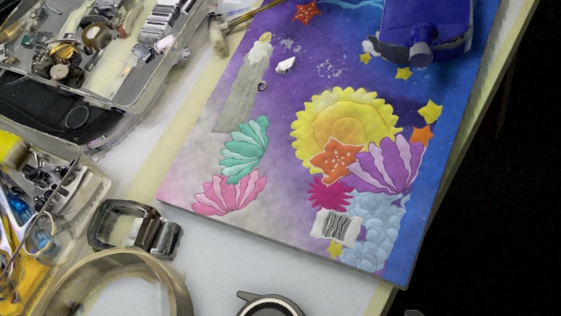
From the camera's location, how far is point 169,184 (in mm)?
295

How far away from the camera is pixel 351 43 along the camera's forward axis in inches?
11.97

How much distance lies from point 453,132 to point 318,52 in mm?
100

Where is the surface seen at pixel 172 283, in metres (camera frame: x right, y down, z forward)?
(-0.057, 0.065, 0.256)

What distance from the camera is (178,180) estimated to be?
29.5cm

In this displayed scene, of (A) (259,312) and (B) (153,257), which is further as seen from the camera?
(B) (153,257)

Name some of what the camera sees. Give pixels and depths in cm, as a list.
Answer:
- purple seashell print notebook (265, 161): 28.3 cm
- metal watch case (159, 234): 28.3 cm

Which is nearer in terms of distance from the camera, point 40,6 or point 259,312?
point 259,312

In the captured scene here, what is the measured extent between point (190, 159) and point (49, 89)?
14.8 centimetres

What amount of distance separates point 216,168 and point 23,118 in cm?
16.6

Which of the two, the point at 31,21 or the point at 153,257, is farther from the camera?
the point at 31,21

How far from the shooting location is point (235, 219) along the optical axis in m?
0.272

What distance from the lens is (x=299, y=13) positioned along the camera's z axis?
32.8 centimetres

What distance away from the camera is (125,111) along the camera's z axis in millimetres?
328

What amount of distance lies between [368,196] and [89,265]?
0.529 feet

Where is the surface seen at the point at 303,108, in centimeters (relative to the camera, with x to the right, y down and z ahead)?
(1.4, -3.0, 29.2)

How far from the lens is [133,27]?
361mm

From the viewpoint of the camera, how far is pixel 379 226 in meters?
0.246
